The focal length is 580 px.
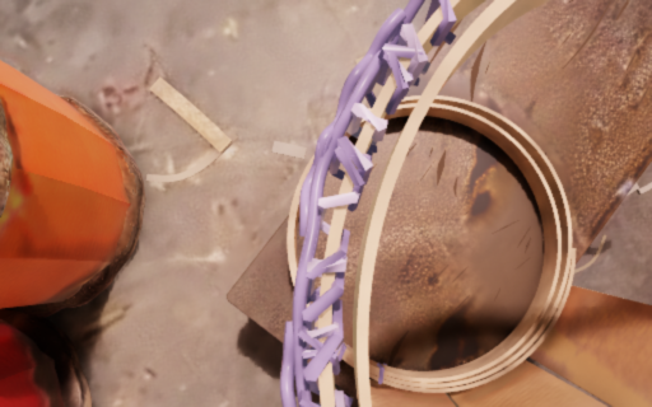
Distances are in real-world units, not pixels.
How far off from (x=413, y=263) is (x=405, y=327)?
0.137 ft

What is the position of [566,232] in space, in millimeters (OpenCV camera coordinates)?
(149, 18, 362)

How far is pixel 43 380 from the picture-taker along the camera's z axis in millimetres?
433

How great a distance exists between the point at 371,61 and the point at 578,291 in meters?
0.272

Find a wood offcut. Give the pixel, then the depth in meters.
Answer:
(185, 110), 0.493 meters

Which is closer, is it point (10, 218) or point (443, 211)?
point (10, 218)

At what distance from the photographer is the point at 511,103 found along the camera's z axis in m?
0.395

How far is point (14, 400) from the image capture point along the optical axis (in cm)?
39.3

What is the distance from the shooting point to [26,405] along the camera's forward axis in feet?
1.323

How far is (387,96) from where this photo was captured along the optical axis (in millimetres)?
126

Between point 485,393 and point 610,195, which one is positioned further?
point 610,195

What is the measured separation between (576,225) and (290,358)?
0.314 metres

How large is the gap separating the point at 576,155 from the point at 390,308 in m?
0.162

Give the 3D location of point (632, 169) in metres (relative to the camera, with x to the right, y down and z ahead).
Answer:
(0.205, -0.023, 0.390)

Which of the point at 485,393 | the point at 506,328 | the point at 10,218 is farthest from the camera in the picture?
the point at 506,328

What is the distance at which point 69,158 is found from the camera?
14.43 inches

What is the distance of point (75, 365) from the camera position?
0.464 metres

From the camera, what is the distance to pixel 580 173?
0.390m
